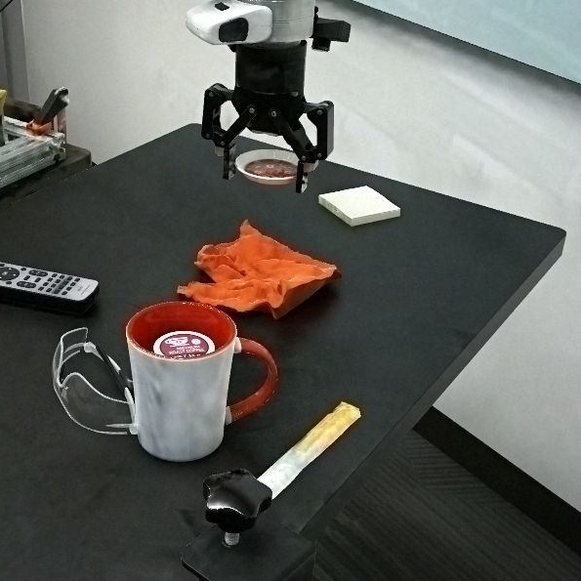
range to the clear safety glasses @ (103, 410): 853 millimeters
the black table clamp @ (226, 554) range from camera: 686 millimeters
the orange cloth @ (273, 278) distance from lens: 1084 millimeters
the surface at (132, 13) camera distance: 2716 millimeters
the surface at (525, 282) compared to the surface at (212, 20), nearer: The surface at (212, 20)
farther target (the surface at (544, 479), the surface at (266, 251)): The surface at (544, 479)
